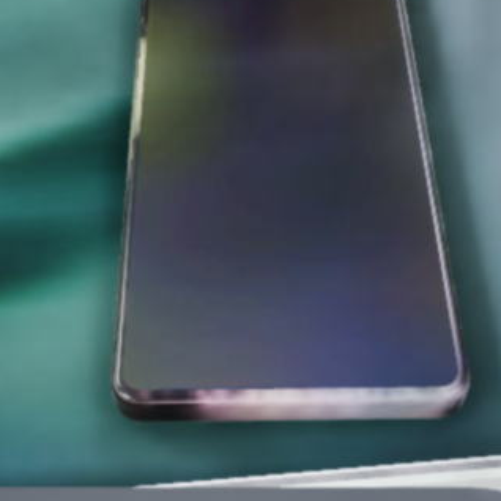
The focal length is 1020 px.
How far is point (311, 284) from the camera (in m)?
0.213
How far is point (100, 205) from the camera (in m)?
0.240
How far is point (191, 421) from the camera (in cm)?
20.2
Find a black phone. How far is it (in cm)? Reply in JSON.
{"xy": [312, 189], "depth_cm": 22.9}
